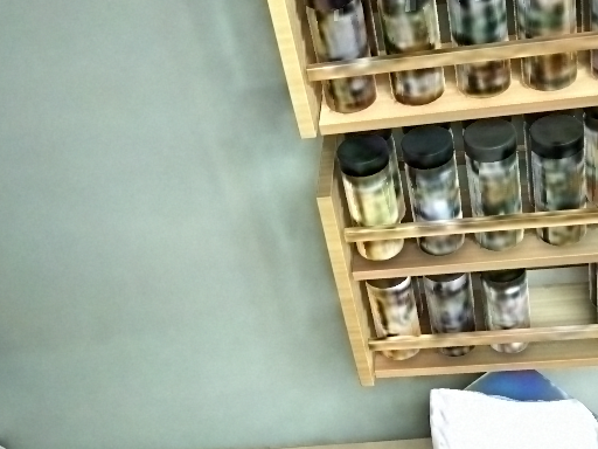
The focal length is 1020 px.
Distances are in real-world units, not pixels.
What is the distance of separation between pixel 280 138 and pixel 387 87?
142 millimetres

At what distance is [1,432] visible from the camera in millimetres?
1179

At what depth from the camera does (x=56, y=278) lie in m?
1.01

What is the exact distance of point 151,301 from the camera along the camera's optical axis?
1029 millimetres

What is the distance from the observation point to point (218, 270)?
3.270 feet

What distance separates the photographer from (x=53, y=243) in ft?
3.23

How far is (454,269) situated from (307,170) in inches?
6.48

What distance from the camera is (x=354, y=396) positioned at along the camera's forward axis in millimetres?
1107

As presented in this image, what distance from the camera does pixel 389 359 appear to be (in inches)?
36.88

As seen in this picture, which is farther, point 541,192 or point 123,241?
point 123,241

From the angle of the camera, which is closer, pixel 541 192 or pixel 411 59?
pixel 411 59

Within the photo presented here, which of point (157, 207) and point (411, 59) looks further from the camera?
point (157, 207)

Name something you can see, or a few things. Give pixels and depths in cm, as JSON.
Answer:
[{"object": "spice rack jar", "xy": [437, 201], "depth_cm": 80.7}]

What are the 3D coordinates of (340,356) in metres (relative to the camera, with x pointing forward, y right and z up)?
(1.067, 0.043, -0.137)

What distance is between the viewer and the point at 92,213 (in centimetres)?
95.7

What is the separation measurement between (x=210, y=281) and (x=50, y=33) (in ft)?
0.98

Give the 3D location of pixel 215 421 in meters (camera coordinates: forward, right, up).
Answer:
(1.147, -0.094, -0.220)

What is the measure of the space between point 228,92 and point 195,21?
0.07m
